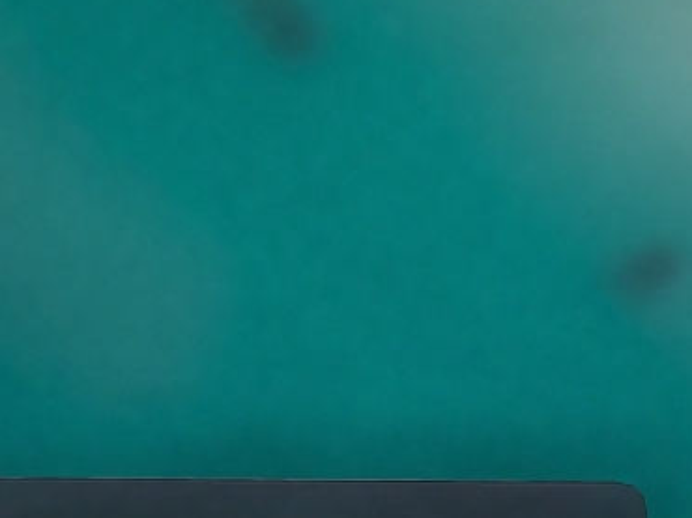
What's the distance to the spot at [513, 66] from the camera position? A rough figure will do. Answer: 6 in
What's the length of the vector from the spot at [513, 66] to the spot at [345, 139]? A rough figure will do. Answer: 1 in
depth of the spot at [670, 36]
A rough figure will do. Answer: 7 in
